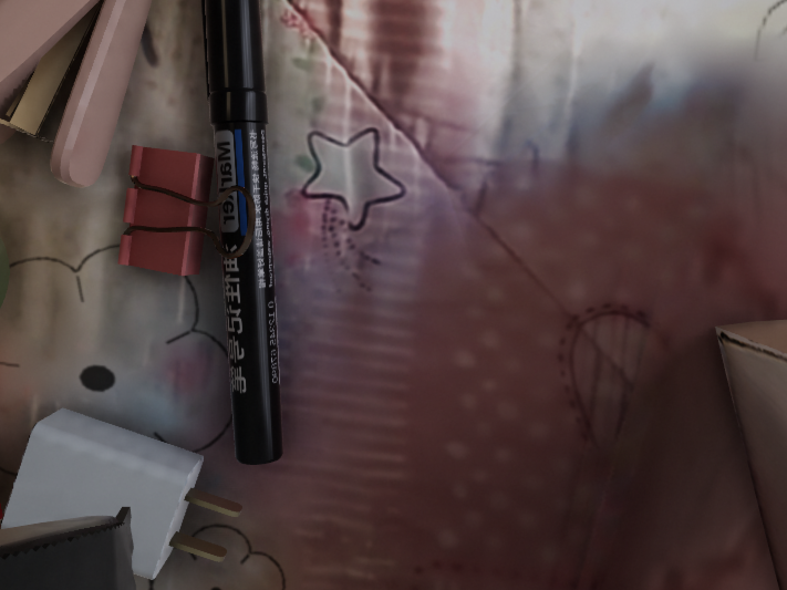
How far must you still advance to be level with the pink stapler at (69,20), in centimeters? Roughly 12.4 cm ahead of the tips.
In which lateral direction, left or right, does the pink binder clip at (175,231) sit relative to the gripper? Easy: left.
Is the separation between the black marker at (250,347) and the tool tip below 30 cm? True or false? true
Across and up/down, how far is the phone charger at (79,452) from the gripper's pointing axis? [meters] The alignment correction needed for the phone charger at (79,452) in the tool frame is 0.091 m to the left and 0.033 m down.
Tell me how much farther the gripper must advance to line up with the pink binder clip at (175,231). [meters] The pink binder clip at (175,231) is 0.133 m ahead.
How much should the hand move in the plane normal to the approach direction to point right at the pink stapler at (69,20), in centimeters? The sideways and vertical offset from the gripper's axis to the pink stapler at (69,20) is 8.9 cm to the left and 7.5 cm up.
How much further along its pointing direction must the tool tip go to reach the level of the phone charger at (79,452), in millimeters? 119 mm more.
